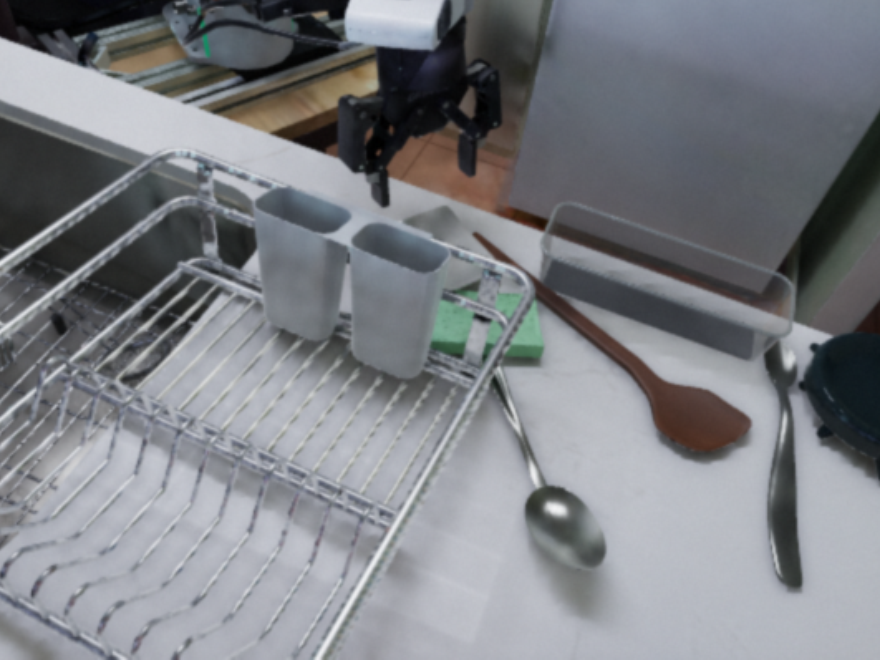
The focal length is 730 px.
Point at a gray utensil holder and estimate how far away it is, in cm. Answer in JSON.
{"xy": [297, 249], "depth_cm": 55.2}
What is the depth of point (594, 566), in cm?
49.2
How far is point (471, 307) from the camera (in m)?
0.572
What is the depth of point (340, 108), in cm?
58.8
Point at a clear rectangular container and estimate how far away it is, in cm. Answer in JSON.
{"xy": [715, 292], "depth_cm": 71.2}
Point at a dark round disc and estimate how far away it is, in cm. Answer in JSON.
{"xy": [875, 385], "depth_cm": 65.8}
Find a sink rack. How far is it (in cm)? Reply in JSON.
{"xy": [55, 322], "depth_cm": 85.3}
